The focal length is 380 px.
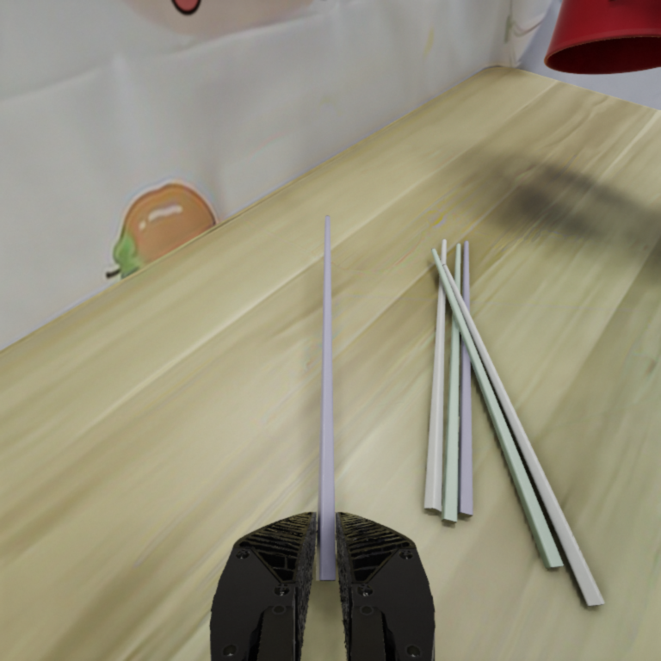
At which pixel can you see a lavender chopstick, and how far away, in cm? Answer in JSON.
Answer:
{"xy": [325, 482], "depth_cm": 18.7}

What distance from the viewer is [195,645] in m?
0.186

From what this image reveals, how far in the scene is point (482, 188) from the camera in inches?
16.33

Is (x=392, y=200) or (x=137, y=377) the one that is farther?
(x=392, y=200)

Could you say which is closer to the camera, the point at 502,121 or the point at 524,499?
the point at 524,499

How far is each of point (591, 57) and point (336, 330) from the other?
1.022 feet

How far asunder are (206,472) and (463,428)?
166 millimetres

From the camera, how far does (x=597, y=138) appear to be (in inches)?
18.89

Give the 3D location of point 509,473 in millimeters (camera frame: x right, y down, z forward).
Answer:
(112, 89, 235)

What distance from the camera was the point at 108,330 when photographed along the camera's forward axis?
0.979 ft

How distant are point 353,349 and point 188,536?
0.161 metres

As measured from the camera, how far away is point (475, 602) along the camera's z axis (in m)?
0.197

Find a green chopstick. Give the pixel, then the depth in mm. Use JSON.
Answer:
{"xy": [541, 533], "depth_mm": 209}

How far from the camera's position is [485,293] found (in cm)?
32.4

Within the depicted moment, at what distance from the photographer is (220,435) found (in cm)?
24.9

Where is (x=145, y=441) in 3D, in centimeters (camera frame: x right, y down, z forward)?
(-12.0, 7.3, 24.6)

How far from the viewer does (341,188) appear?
412 millimetres

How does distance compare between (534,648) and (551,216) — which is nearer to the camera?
(534,648)

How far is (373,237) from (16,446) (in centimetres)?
31.8
